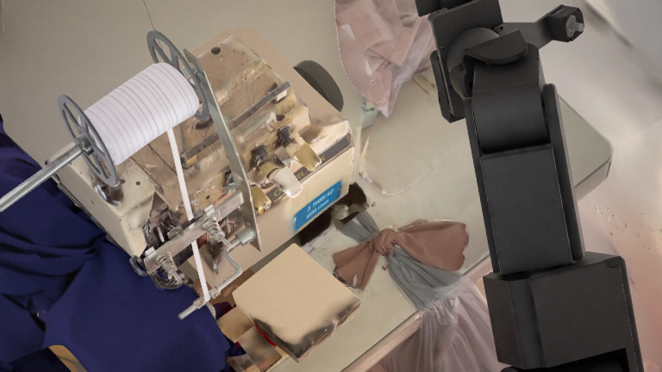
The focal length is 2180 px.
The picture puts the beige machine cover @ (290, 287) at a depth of 6.5 feet.
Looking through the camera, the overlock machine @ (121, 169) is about 6.1 feet away.
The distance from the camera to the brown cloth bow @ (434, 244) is 6.7 feet.
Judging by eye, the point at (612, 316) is 6.0 feet from the camera.
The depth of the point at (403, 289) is 6.7 feet.
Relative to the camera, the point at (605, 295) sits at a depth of 6.0 feet.
